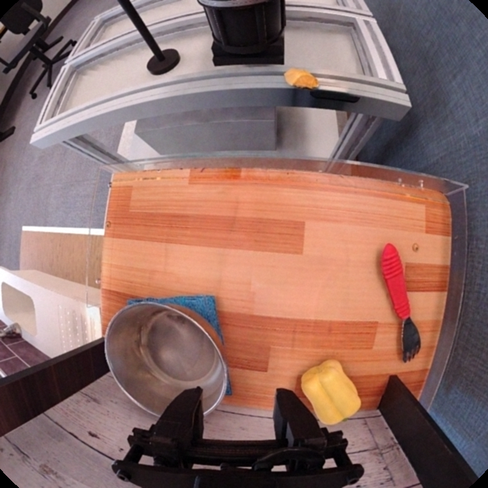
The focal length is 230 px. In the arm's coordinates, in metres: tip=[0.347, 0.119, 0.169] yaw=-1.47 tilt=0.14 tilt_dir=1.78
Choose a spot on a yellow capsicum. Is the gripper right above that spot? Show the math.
Yellow capsicum: pixel (333, 408)
Spot straight below the gripper: (254, 347)
Offset right in the picture ≈ 0.075 m
Offset up in the picture ≈ -0.046 m
Picture right, in the arm's axes = (cos(yaw), sin(yaw)) = (cos(-1.47), sin(-1.47)) = (0.101, -0.995)
Picture up, in the arm's axes = (-sin(yaw), cos(yaw)) = (0.995, 0.101)
Move = offset right * picture right + offset up * picture up = 0.075 * (0.101, -0.995) + (-0.046) * (0.995, 0.101) = (-0.038, -0.079) m
Goal = tip + move = (0.347, 0.119) + (-0.038, -0.079) = (0.309, 0.040) m
Length of the move = sqrt((-0.038)^2 + (-0.079)^2) = 0.088 m
Lined up (within 0.02 m)? 0.088 >= 0.02, so no
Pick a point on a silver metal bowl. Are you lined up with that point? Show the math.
Silver metal bowl: pixel (175, 352)
Spot straight below the gripper: (254, 347)
Offset right in the picture ≈ -0.080 m
Offset up in the picture ≈ -0.011 m
Picture right, in the arm's axes = (cos(yaw), sin(yaw)) = (cos(-1.47), sin(-1.47)) = (0.101, -0.995)
Picture up, in the arm's axes = (-sin(yaw), cos(yaw)) = (0.995, 0.101)
Move = offset right * picture right + offset up * picture up = -0.080 * (0.101, -0.995) + (-0.011) * (0.995, 0.101) = (-0.019, 0.078) m
Goal = tip + move = (0.347, 0.119) + (-0.019, 0.078) = (0.328, 0.197) m
Length of the move = sqrt((-0.019)^2 + 0.078^2) = 0.080 m
Lined up (within 0.02 m)? 0.080 >= 0.02, so no
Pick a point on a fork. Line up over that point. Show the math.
Fork: pixel (413, 338)
Spot straight below the gripper: (254, 347)
Offset right in the picture ≈ 0.168 m
Offset up in the picture ≈ 0.002 m
Picture right, in the arm's axes = (cos(yaw), sin(yaw)) = (cos(-1.47), sin(-1.47)) = (0.101, -0.995)
Picture up, in the arm's axes = (-sin(yaw), cos(yaw)) = (0.995, 0.101)
Move = offset right * picture right + offset up * picture up = 0.168 * (0.101, -0.995) + 0.002 * (0.995, 0.101) = (0.019, -0.167) m
Goal = tip + move = (0.347, 0.119) + (0.019, -0.167) = (0.366, -0.048) m
Length of the move = sqrt(0.019^2 + (-0.167)^2) = 0.168 m
Lined up to begin with (within 0.02 m)? 0.168 >= 0.02, so no
